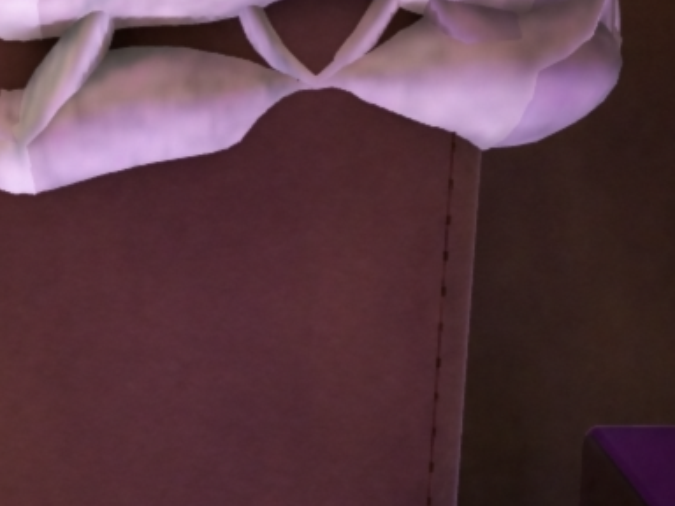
Prompt: Who's farther from the camera here, pixel x=591, y=11 or pixel x=647, y=192?
(1) pixel x=647, y=192
(2) pixel x=591, y=11
Response: 1

Prompt: What depth does the camera see pixel x=420, y=325 at?
(1) 0.253 meters
(2) 0.536 meters
Response: 1

Prompt: How far is pixel x=306, y=387 from where the picture was taken?
(1) 0.528 meters
(2) 0.252 meters
Response: 2

Prompt: Say the depth of pixel x=280, y=11.
(1) 0.410 meters
(2) 0.243 meters
Response: 2

Prompt: distance camera pixel x=236, y=352
(1) 0.715 meters
(2) 0.147 meters
(3) 0.250 meters
(4) 0.422 meters
Response: 3

